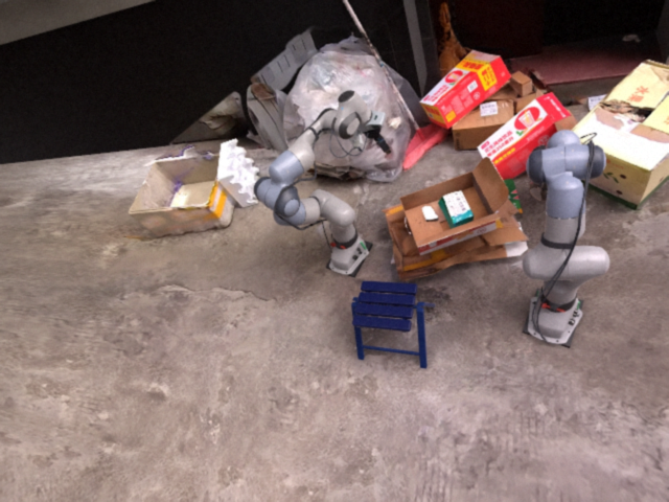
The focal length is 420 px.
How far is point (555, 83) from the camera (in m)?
2.108
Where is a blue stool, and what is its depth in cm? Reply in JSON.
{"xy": [400, 306], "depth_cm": 162.6}
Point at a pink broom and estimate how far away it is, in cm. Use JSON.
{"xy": [423, 134], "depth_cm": 235.2}
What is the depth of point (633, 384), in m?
1.451
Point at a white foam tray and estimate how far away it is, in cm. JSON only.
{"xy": [241, 181], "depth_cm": 253.5}
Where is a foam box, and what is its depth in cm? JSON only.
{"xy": [188, 207], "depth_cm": 239.7}
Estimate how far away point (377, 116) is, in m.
1.714
